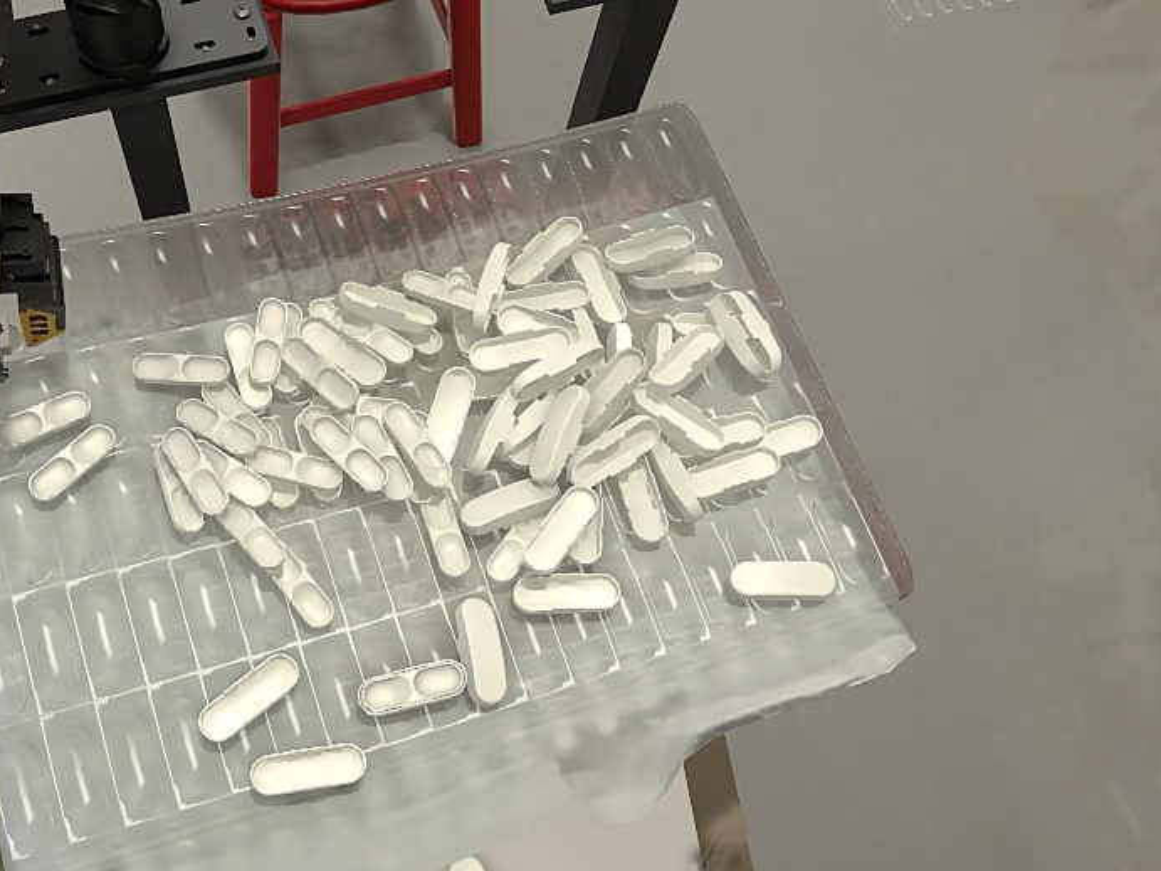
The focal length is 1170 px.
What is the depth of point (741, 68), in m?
1.62
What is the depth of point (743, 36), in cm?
163.9
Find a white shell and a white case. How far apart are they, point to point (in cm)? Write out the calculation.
White shell: at (595, 274), depth ≈ 83.2 cm
White case: at (488, 666), depth ≈ 72.6 cm
Offset across the image ≈ 27.4 cm
Depth offset = 83.2 - 72.6 = 10.6 cm
Total distance = sqrt(offset across the image^2 + depth offset^2) = sqrt(27.4^2 + 10.6^2) = 29.4 cm
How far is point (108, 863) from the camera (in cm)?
67.9
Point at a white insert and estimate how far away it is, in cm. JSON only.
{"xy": [207, 421], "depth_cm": 75.9}
